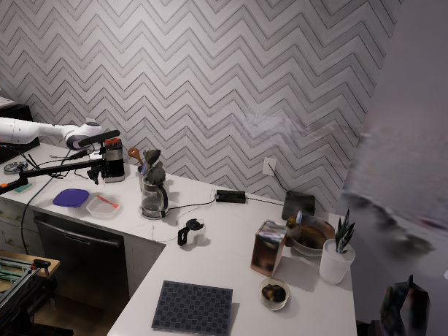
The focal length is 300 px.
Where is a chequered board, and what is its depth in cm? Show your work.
Pixel: (188, 303)
Edge pixels: (157, 303), (230, 313)
Size in pixels = sqrt((230 - 157)^2 + (313 - 303)^2) = 74 px
Actual size ≈ 30.1 cm
Depth = focal length * actual size / size in pixels = 300 * 30.1 / 74 = 122.0 cm
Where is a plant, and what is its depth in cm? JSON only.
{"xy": [339, 251], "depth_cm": 139.4}
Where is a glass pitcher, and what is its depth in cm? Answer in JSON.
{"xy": [157, 203], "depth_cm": 167.4}
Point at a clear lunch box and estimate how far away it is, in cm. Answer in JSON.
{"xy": [97, 205], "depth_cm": 177.0}
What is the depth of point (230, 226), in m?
1.741
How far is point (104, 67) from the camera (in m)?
1.923
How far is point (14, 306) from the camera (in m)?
1.354
